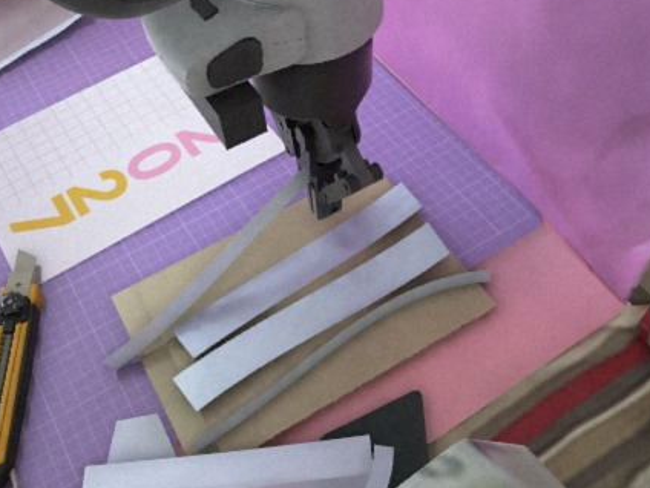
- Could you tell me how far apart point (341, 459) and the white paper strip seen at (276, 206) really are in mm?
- 179 millimetres
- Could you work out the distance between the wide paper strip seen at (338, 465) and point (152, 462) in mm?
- 121 millimetres
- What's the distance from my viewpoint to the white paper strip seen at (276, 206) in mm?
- 500 millimetres
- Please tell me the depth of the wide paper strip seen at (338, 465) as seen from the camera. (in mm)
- 427 millimetres
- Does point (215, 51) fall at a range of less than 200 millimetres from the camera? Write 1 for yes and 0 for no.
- 0
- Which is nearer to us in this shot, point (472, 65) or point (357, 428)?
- Point (357, 428)
